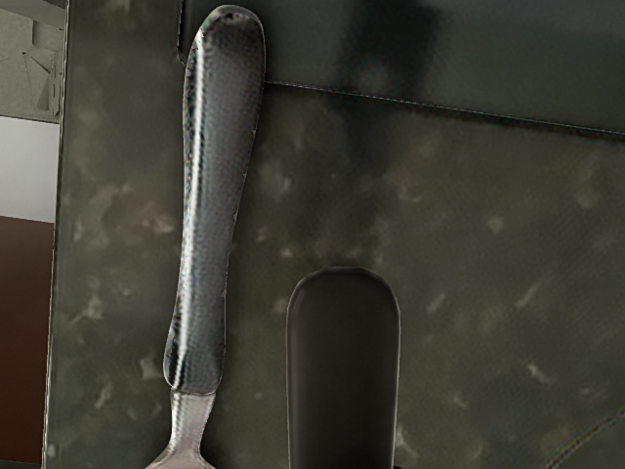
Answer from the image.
What depth would a depth sensor at the camera report for the small knife at pixel 331,412 in centimetres? Leave out the unit.
9.5
Can you estimate how far the small knife at pixel 331,412 is from pixel 344,448 in centimetres? Leave out the unit.
0.7
Quick check: how far is pixel 55,62 from the steel spoon at pixel 196,356 in centimetres? Leave out the unit.
76.5
More than 12 cm between the camera and the steel spoon at pixel 196,356?
Yes.
whats closer to the camera pixel 20,43 or pixel 394,311
pixel 394,311
From the camera's point of view, is pixel 55,62 or pixel 32,402 farther away?
pixel 55,62
